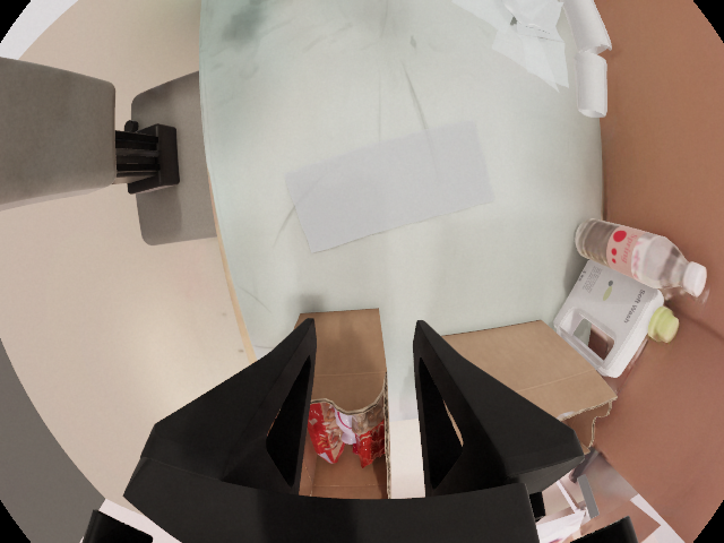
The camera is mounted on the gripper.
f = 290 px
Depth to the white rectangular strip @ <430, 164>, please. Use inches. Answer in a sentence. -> The range from the camera to the white rectangular strip @ <430, 164> is 13.2 in.
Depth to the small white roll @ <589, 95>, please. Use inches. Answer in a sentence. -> The distance from the camera to the small white roll @ <589, 95> is 10.5 in.
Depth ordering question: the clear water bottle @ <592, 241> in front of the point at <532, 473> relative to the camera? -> no
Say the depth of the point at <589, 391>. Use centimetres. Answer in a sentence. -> In this image, the depth of the point at <589, 391> is roughly 23.8 cm.
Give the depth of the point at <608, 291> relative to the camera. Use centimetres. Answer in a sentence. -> The camera sees the point at <608, 291> at a depth of 31.1 cm.
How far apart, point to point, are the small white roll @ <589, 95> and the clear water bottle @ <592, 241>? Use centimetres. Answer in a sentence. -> distance from the small white roll @ <589, 95> to the clear water bottle @ <592, 241> is roughly 20.6 cm
